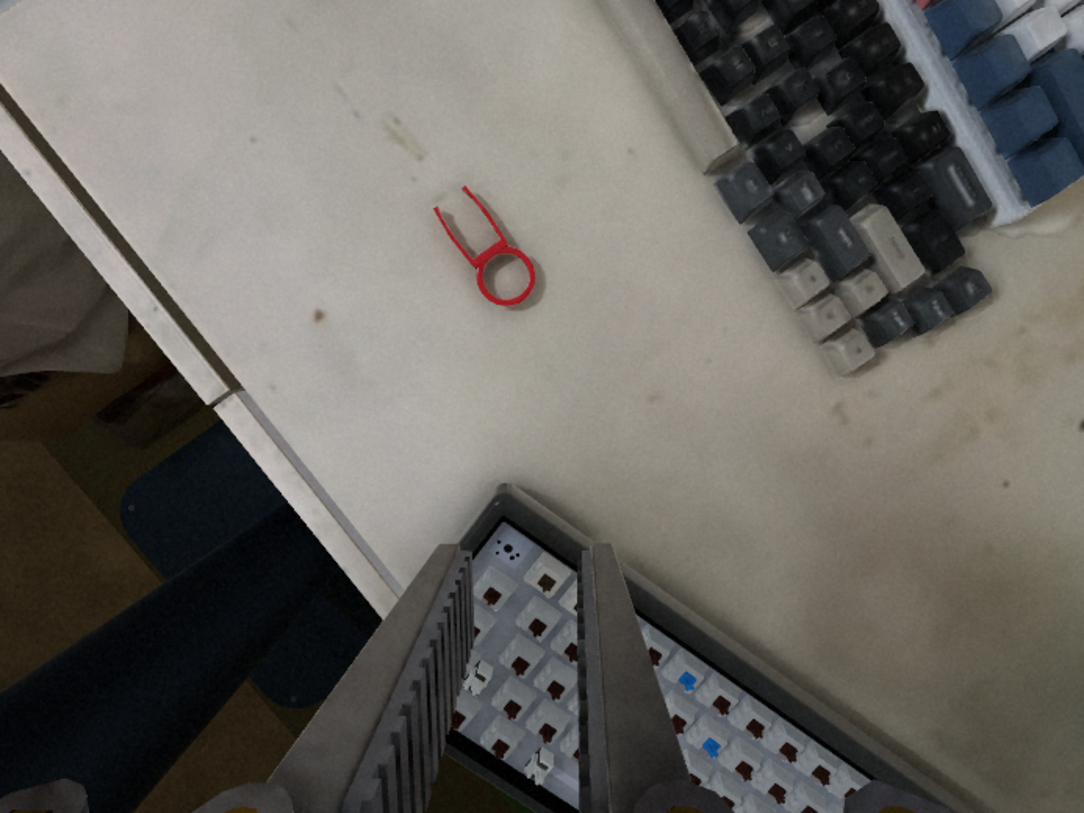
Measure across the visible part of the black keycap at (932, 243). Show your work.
True size ~ 2.7 cm
Edge pixels: (916, 217), (946, 267)
Size in the image = sqrt((946 - 916)**2 + (267 - 217)**2) = 58 px
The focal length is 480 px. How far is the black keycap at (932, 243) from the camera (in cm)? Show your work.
Distance = focal length * true size / size in the image = 480 * 2.7 / 58 = 22.3 cm
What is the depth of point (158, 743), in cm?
41.9
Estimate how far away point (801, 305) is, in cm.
21.9
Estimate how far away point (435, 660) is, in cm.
7.7
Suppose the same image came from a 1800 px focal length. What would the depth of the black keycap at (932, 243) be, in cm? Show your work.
Distance = focal length * true size / size in the image = 1800 * 2.7 / 58 = 83.8 cm
